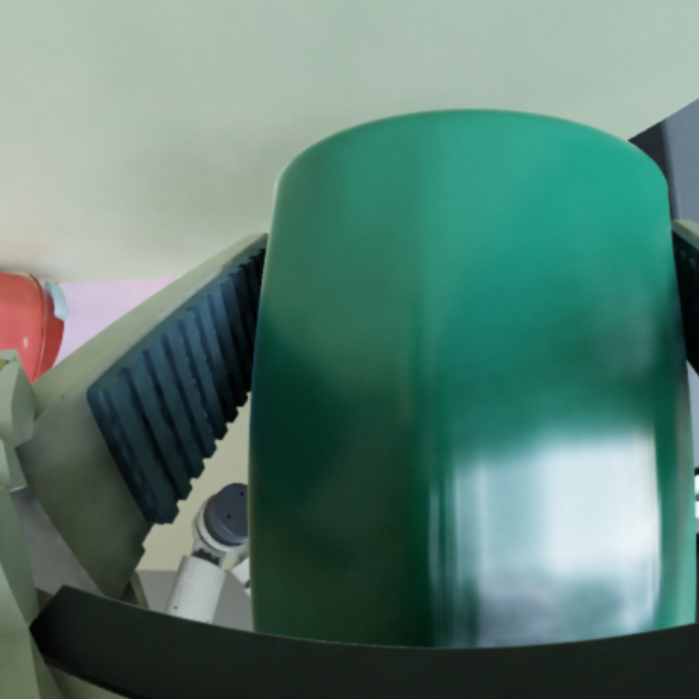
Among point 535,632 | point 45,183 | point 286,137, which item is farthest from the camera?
point 45,183

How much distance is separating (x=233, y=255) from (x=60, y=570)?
0.055m

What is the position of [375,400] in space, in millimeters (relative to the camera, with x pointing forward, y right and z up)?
(50, 3, -5)

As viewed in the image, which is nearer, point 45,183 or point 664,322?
point 664,322

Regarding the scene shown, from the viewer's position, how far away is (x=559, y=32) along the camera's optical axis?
0.227 feet

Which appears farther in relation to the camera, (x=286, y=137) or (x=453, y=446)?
(x=286, y=137)

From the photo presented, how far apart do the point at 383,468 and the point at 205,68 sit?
0.278 ft

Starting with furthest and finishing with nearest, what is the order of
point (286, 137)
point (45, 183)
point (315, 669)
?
1. point (45, 183)
2. point (286, 137)
3. point (315, 669)

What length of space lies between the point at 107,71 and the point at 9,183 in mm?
89

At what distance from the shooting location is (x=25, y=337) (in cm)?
28.3

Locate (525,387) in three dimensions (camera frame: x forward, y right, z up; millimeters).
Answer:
(46, 17, -4)

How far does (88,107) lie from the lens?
10.0 centimetres

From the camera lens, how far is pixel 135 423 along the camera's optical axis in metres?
0.052

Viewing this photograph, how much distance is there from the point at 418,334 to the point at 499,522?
0.065 feet

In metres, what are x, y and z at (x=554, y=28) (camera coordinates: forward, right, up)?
(0.068, 0.032, 0.056)

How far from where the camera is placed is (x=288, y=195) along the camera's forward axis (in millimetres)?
63

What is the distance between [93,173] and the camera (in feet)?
0.465

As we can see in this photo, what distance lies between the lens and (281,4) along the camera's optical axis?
0.224ft

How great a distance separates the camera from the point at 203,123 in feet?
0.370

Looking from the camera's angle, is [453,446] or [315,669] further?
[453,446]

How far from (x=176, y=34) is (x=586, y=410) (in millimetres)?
90

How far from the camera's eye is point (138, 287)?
0.635m

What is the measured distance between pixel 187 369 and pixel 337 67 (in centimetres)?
6.5
